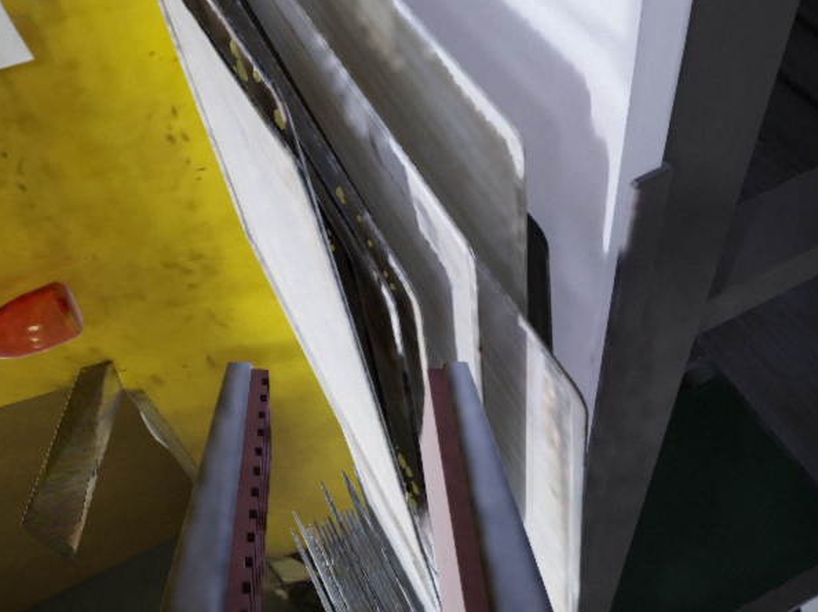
the baking tray at pixel (252, 142) left-right offset from the fingertips	Left: 42mm
side offset from the fingertips to the spot at pixel (435, 314)	Right: 43mm
side offset from the fingertips to the spot at pixel (525, 206)	Right: 62mm
the baking tray at pixel (252, 142) along-axis offset from the gripper tips	312mm
the spot at pixel (435, 314) offset from the fingertips along pointing direction	190mm
